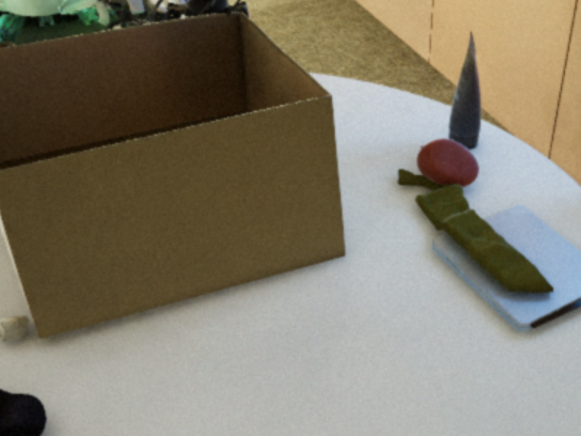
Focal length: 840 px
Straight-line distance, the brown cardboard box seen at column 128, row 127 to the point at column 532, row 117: 6.1 feet.
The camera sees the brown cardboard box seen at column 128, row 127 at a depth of 4.9 feet.
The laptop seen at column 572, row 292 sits 4.0 feet from the camera.
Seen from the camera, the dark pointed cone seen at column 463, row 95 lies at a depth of 5.1 feet.
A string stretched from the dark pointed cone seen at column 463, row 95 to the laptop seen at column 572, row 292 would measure 1.6 feet.
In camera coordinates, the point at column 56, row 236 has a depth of 3.8 feet.
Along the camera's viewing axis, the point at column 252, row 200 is 4.1 feet out.
